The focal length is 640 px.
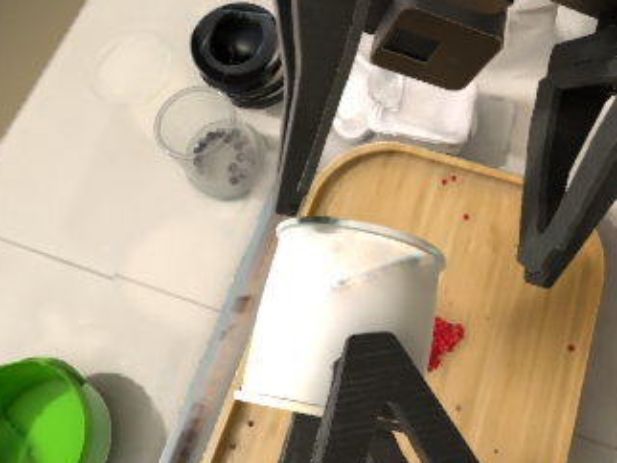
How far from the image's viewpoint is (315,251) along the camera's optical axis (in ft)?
0.535

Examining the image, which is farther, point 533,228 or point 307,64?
point 533,228

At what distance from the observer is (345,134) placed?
507 mm

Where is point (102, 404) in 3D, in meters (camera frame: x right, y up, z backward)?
(-0.138, -0.116, -0.480)

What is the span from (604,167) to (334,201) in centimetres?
32.4

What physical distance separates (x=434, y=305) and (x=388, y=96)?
32.6 cm

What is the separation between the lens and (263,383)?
6.28 inches

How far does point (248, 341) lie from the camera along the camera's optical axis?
458mm

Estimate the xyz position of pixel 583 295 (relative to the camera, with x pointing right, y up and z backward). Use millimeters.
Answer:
(182, -43, -415)

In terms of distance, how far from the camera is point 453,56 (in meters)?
0.228

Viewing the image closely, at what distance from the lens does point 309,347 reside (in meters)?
0.155

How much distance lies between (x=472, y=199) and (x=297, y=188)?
32.2cm

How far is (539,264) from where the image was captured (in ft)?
0.547

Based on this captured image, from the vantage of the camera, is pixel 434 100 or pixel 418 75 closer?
pixel 418 75

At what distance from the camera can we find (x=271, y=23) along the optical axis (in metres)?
0.494

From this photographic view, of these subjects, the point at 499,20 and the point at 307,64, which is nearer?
the point at 307,64

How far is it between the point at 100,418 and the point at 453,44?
359mm
